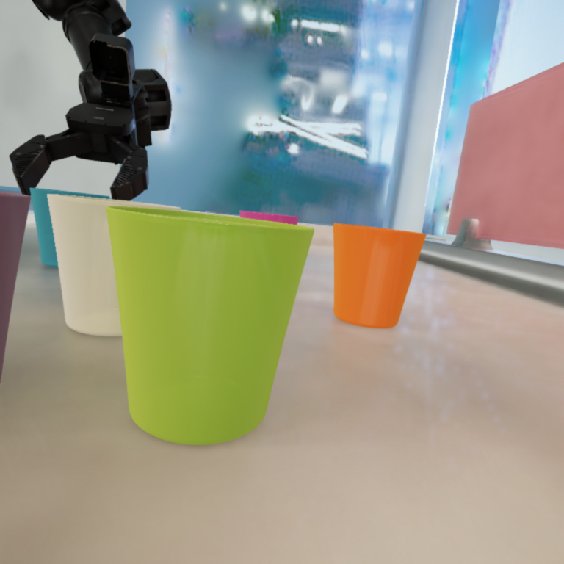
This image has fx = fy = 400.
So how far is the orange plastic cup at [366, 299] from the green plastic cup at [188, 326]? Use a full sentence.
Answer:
Measured point to point, the orange plastic cup at [366, 299] and the green plastic cup at [188, 326] are 22.3 cm apart.
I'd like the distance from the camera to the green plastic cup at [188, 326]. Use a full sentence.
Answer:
The depth at the green plastic cup at [188, 326] is 13.2 cm.
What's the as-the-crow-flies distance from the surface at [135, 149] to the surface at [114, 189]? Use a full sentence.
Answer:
The surface at [135, 149] and the surface at [114, 189] are 9.4 cm apart.
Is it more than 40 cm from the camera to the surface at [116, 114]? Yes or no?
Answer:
Yes
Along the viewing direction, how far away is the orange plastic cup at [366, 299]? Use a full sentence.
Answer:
The distance from the camera to the orange plastic cup at [366, 299] is 33.1 cm.
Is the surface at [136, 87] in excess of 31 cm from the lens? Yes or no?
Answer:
Yes
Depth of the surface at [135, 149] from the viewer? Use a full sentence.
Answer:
From the viewpoint of this photo, the surface at [135, 149] is 51.5 cm away.
